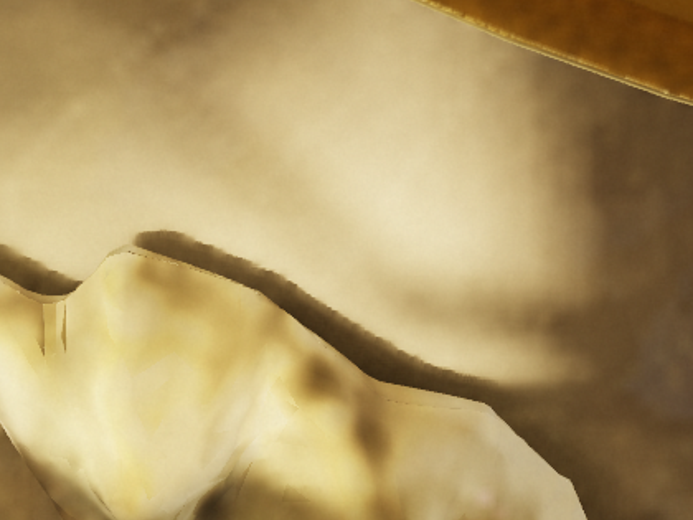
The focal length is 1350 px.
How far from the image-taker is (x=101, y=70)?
115 millimetres

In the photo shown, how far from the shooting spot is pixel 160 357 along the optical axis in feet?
0.389

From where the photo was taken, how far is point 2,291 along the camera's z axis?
0.403 ft

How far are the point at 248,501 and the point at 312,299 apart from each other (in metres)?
0.020

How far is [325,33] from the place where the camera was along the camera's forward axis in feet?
0.374

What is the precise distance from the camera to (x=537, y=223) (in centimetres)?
12.7

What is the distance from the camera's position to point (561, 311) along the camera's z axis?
0.439 feet

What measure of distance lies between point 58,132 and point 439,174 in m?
0.034

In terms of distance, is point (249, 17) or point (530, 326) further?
point (530, 326)

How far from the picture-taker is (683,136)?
0.400ft

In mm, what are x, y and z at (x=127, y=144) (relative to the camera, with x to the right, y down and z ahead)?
(-19, -10, 120)

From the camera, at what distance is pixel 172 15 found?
0.112 m

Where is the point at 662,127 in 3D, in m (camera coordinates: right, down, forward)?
(0.028, -0.012, 0.121)

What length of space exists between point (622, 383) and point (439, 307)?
0.071 ft

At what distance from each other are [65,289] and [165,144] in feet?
0.066

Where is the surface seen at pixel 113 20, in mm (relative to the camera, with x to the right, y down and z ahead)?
(-19, -20, 112)

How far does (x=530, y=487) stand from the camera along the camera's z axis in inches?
5.28

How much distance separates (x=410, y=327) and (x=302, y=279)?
0.48 inches
